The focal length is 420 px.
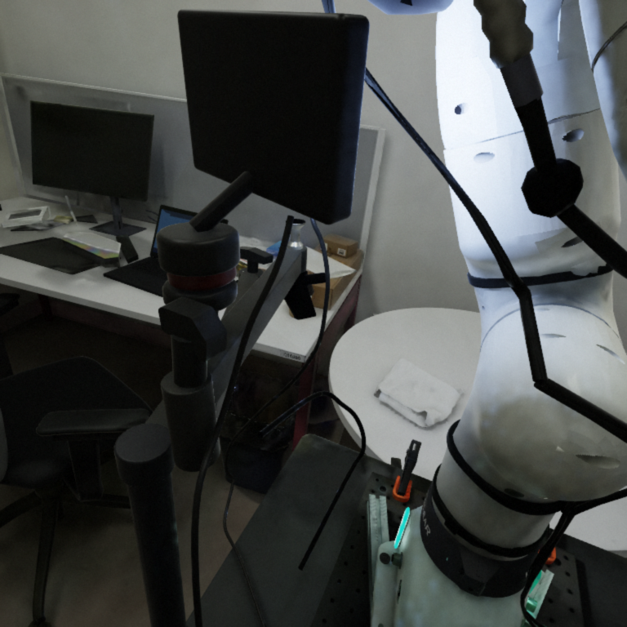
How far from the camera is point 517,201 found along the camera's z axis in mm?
277

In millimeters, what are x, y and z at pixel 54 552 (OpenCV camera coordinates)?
(-839, 773, 1373)

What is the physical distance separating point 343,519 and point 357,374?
0.531 metres

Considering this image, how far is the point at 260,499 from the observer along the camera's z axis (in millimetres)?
1622

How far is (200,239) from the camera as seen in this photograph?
0.235 m

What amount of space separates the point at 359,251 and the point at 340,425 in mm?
702

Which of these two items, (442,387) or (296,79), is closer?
(296,79)

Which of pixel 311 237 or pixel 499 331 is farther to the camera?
pixel 311 237

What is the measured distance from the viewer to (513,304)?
0.366 m

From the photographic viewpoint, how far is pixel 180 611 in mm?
363

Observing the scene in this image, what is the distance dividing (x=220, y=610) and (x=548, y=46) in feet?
2.035

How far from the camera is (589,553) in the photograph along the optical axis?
622 millimetres

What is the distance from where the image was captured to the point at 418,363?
3.962 ft

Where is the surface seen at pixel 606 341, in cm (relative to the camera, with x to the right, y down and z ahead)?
(20.8, 2.0, 30.1)

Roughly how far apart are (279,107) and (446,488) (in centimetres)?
38.1

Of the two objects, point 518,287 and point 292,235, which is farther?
point 292,235

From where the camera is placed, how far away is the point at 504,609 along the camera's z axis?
41.0 centimetres
